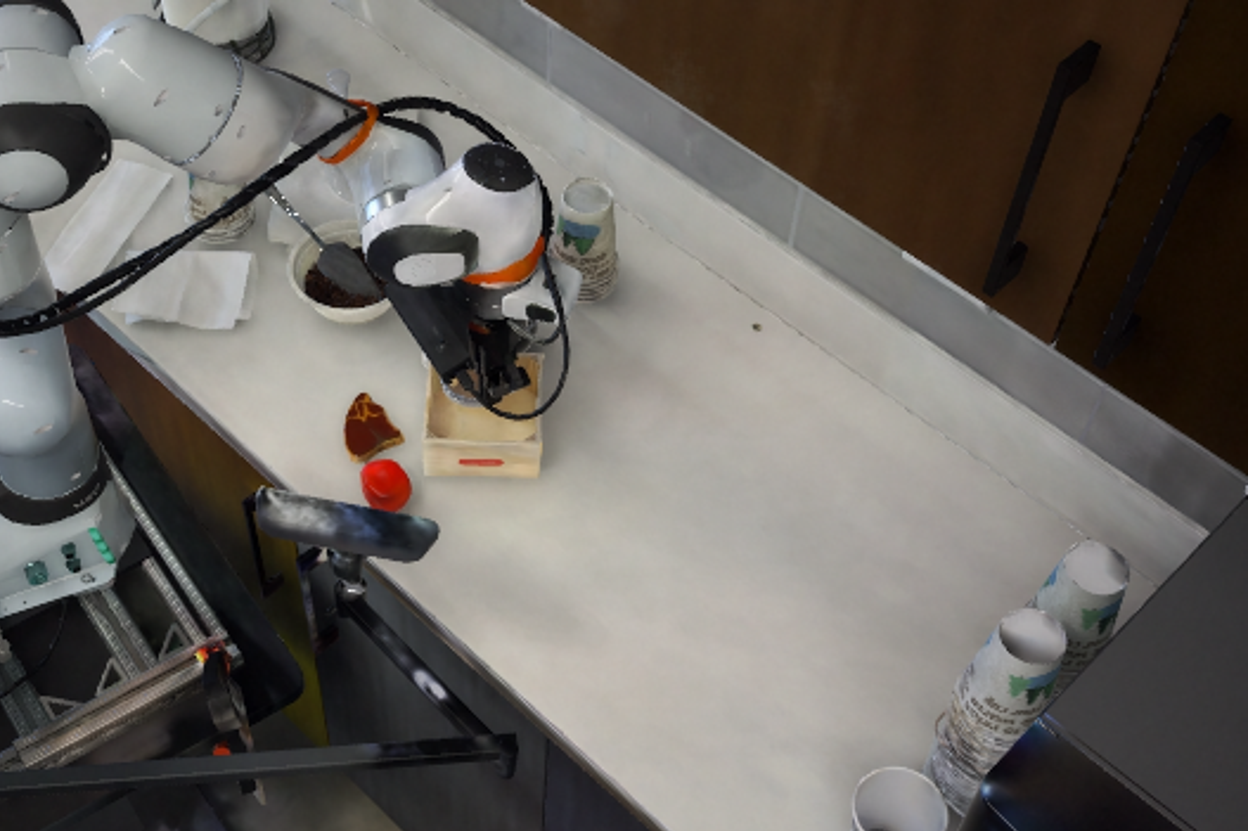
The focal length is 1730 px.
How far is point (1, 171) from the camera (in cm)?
141.6
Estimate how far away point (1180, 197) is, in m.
1.093
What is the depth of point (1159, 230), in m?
1.121
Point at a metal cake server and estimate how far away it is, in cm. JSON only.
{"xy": [349, 278], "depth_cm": 212.9}
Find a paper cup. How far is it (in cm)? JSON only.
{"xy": [901, 796], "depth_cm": 166.4}
